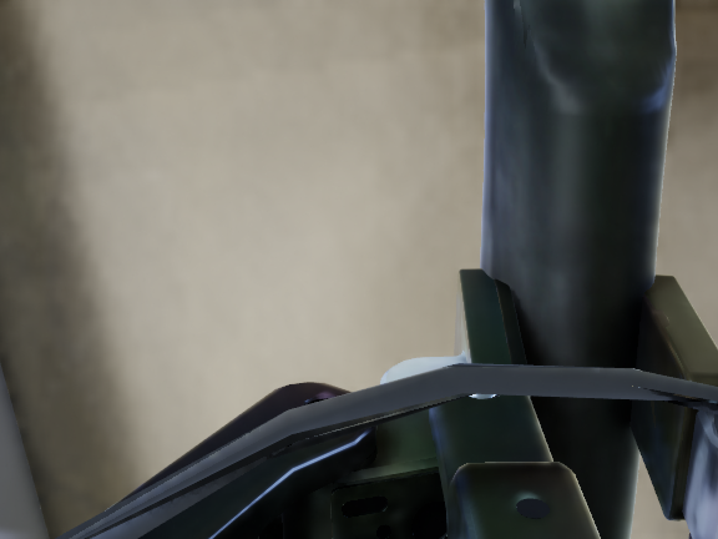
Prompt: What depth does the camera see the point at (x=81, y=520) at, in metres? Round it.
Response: 0.46 m

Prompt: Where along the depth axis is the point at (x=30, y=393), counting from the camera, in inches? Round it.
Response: 17 in

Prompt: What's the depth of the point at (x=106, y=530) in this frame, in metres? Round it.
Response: 0.09 m

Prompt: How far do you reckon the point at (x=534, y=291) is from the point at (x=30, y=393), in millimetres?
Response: 324 mm

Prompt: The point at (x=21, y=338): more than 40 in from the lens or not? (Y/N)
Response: N

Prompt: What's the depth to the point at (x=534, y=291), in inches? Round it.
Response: 6 in

